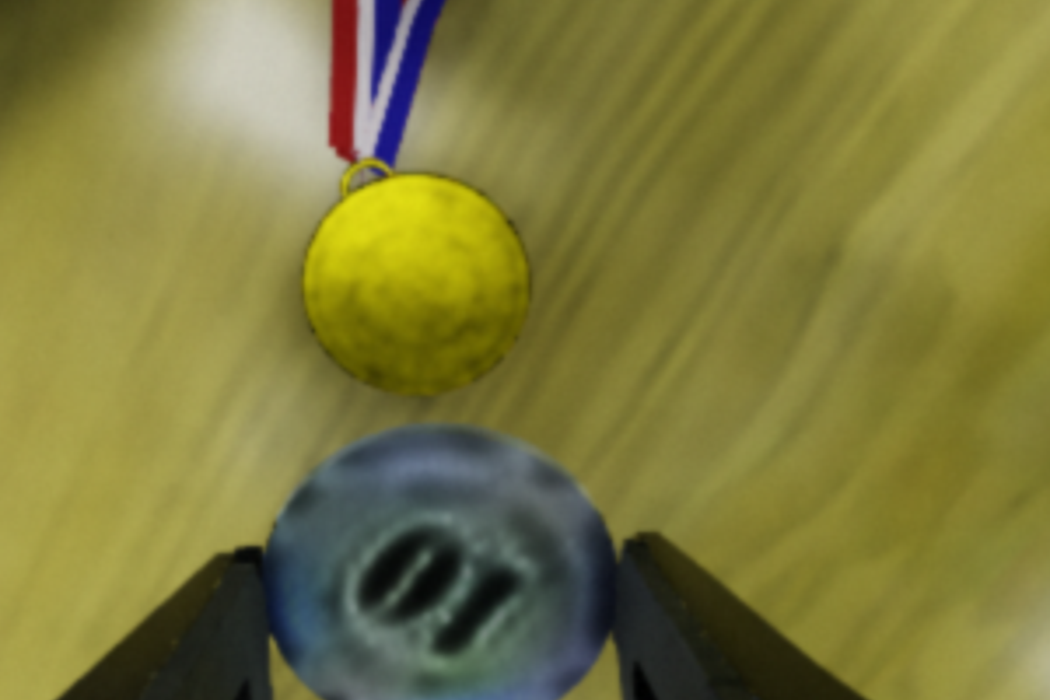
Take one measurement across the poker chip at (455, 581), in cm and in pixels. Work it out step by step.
Physical size ≈ 3.9 cm
Edge pixels: (263, 581), (615, 581)
Size in pixels = 615 − 263 = 352 px
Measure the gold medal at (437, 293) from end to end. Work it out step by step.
Physical size ≈ 3.7 cm
Edge pixels: (315, 232), (520, 335)
Size in pixels = √((520 − 315)² + (335 − 232)²) = 229 px
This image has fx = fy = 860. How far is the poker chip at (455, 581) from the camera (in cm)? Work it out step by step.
Depth = focal length × physical size ÷ size in pixels = 860 × 3.9 ÷ 352 = 9.5 cm
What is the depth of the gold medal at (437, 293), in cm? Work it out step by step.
Depth = focal length × physical size ÷ size in pixels = 860 × 3.7 ÷ 229 = 13.9 cm
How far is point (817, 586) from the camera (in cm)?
15.7
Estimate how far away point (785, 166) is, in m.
0.130
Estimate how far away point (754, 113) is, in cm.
12.7
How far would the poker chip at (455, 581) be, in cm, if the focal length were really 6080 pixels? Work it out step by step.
Depth = focal length × physical size ÷ size in pixels = 6080 × 3.9 ÷ 352 = 67.4 cm
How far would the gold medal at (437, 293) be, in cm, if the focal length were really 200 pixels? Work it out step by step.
Depth = focal length × physical size ÷ size in pixels = 200 × 3.7 ÷ 229 = 3.2 cm
